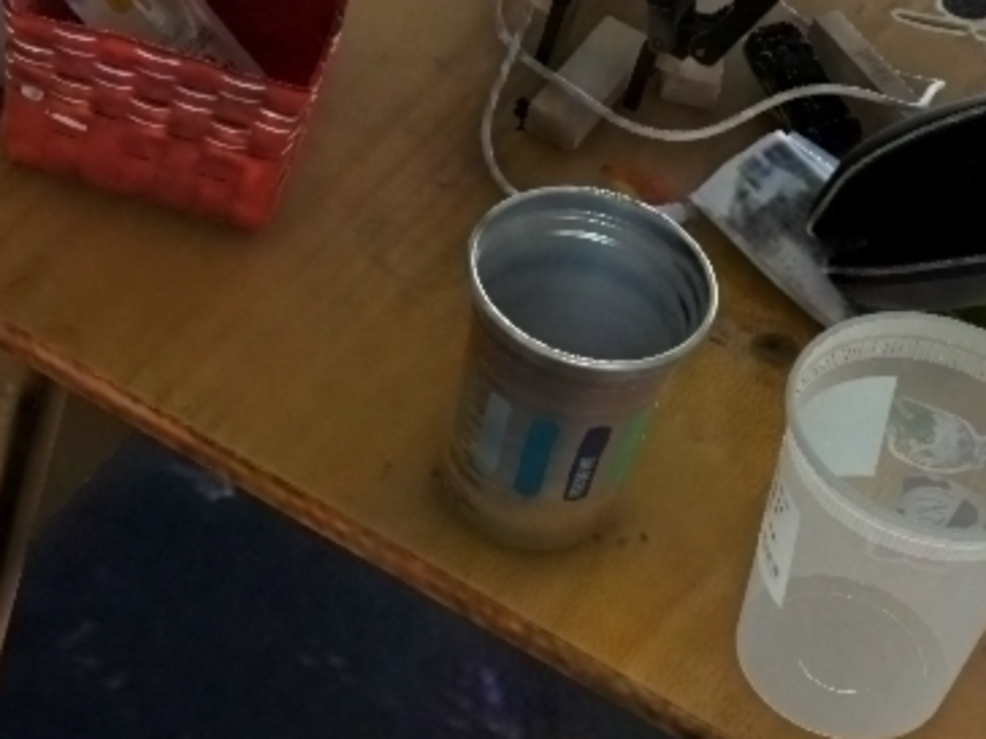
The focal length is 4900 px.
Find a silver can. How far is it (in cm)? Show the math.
Position in the image: (545, 439)
Edges: (459, 516), (635, 200)
Apparent span = √((635 - 459)² + (516 - 200)²) = 362 px
Real span ≈ 14.4 cm
Distance from the camera = focal length × real span / apparent span = 4900 × 14.4 / 362 = 194.9 cm
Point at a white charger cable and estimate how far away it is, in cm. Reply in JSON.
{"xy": [629, 125], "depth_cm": 208.8}
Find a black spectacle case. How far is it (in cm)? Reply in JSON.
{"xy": [954, 223], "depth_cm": 206.5}
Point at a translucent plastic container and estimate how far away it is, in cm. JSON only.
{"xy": [881, 564], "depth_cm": 182.7}
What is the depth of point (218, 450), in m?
1.95
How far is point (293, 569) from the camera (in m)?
2.65
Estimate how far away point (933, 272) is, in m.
2.02
